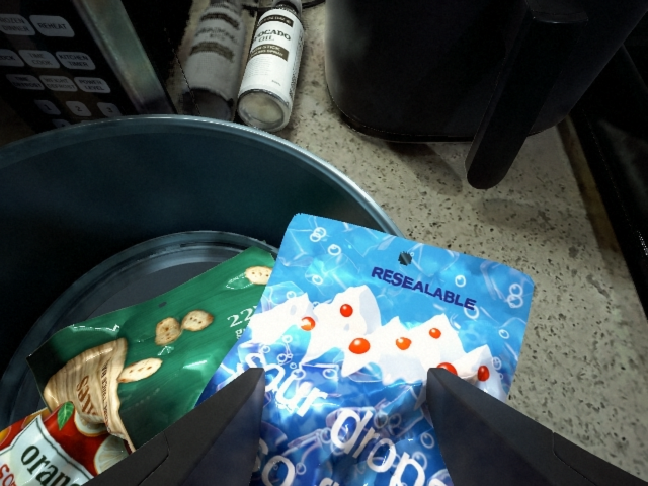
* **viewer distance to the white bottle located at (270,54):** 339 mm
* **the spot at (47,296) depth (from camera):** 235 mm
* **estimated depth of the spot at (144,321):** 211 mm
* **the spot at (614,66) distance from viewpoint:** 332 mm
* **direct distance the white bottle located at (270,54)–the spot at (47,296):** 278 mm
